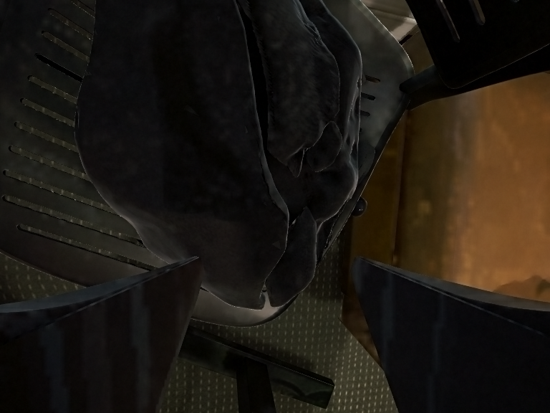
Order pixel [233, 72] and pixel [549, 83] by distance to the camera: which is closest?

pixel [233, 72]

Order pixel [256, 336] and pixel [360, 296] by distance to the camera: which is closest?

pixel [360, 296]

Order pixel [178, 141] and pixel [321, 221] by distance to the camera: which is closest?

pixel [178, 141]

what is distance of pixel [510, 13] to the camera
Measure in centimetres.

18.8

